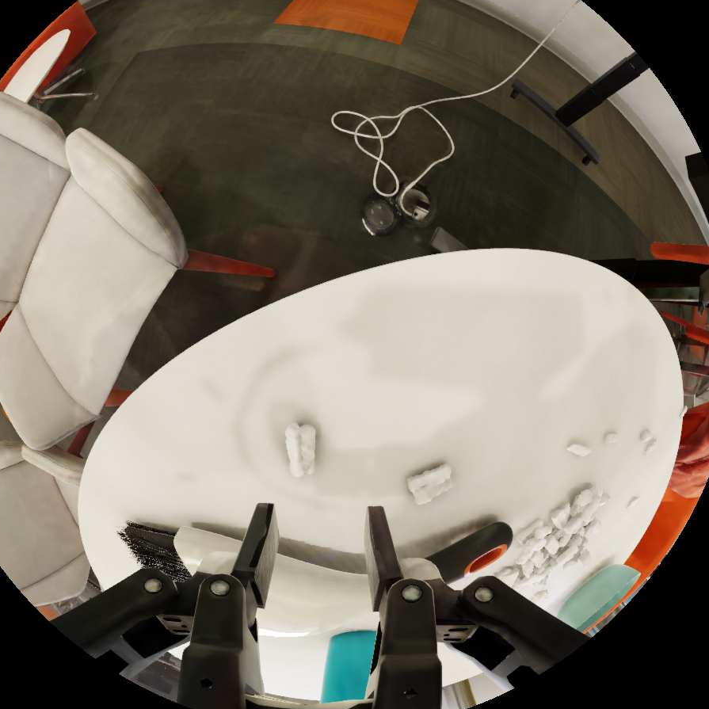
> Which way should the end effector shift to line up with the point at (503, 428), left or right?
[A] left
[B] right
B
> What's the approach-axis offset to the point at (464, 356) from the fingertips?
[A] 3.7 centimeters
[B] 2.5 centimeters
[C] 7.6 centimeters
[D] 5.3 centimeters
D
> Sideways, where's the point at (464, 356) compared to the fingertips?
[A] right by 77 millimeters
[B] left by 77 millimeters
A
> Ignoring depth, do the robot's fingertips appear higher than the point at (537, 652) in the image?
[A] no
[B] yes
B
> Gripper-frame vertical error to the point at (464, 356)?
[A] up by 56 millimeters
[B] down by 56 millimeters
A
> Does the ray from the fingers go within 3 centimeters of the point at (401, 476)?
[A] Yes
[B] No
B
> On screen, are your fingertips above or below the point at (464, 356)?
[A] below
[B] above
A
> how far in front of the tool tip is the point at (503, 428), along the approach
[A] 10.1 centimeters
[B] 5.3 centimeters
B
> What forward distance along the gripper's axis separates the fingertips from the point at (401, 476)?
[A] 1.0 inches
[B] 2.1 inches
B
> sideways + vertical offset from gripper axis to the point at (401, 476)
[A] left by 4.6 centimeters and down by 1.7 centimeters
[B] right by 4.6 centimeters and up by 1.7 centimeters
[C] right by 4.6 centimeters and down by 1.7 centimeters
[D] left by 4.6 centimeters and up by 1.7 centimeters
C
